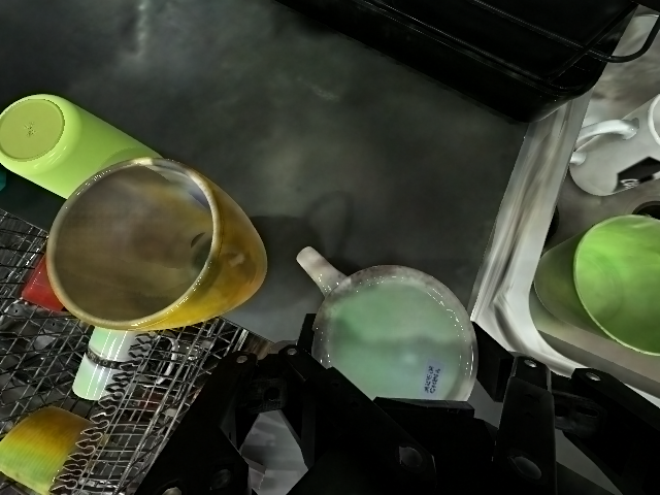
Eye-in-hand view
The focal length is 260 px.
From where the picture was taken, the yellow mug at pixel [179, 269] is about 20.9 centimeters away.
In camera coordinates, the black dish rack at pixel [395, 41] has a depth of 24.3 centimeters.
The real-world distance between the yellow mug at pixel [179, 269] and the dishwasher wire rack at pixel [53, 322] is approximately 54.0 centimeters.
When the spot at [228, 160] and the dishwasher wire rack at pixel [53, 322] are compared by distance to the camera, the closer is the spot at [228, 160].
